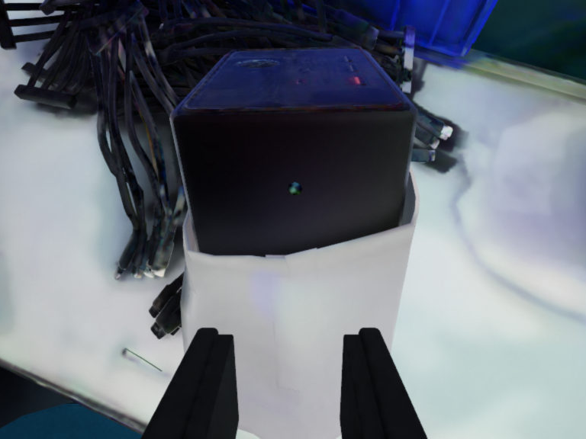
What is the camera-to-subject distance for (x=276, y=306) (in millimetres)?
118

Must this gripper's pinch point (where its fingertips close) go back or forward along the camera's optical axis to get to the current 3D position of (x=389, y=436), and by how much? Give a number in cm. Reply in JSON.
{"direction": "back", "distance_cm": 2.7}

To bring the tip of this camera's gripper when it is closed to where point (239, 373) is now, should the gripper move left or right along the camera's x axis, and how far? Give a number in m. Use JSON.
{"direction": "left", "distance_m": 0.019}

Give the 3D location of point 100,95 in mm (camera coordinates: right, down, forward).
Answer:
(-137, -88, 274)

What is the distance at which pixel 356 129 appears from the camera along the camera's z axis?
0.331ft

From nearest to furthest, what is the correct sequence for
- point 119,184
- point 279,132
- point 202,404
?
1. point 202,404
2. point 279,132
3. point 119,184

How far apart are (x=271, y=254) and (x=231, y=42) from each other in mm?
253

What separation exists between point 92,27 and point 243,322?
0.28 meters

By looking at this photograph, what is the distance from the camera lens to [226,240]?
121 millimetres

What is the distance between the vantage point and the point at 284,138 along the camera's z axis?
0.10 m

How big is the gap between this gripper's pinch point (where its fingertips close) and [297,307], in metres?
0.04

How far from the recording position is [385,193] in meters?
0.11

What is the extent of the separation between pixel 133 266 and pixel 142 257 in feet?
0.04

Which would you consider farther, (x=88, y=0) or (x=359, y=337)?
(x=88, y=0)

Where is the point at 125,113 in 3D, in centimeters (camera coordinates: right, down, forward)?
(-11.5, -7.3, 26.4)

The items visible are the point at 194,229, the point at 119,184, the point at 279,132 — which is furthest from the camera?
the point at 119,184

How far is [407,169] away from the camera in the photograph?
11.1cm

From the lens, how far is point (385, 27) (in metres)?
0.32

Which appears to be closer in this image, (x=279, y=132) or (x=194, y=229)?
(x=279, y=132)

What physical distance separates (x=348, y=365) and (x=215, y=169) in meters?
0.07

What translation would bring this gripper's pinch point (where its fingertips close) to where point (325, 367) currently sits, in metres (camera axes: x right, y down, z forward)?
(0.012, 0.018, 0.051)

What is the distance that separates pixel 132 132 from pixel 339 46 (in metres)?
0.16

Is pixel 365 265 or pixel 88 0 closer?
pixel 365 265

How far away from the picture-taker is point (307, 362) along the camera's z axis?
0.415 ft

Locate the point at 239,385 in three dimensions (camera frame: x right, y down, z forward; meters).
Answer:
(-0.020, 0.062, 0.144)

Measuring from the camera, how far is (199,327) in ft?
0.43

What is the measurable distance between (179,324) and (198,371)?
198 millimetres
